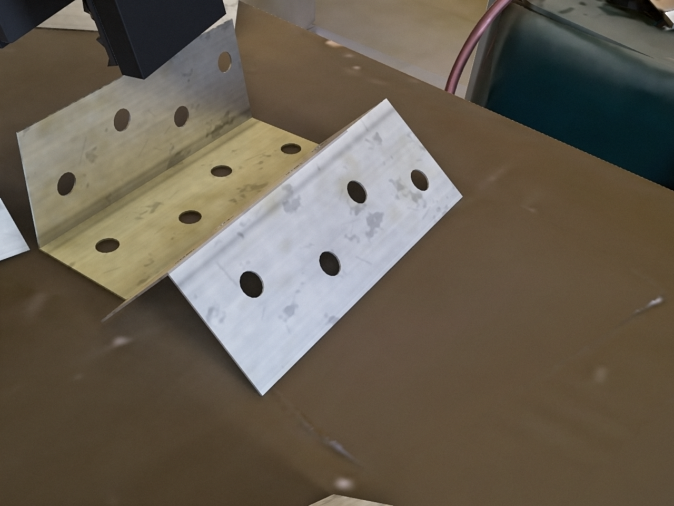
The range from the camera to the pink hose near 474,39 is 101.1 cm.
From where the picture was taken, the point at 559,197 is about 22.9 cm away.
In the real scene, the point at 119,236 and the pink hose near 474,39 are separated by 85.8 cm, point to point.
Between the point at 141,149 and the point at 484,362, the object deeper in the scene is the point at 141,149.
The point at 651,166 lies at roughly 94.3 cm from the camera.
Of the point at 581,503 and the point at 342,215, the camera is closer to the point at 581,503.
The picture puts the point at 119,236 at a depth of 21.2 cm.
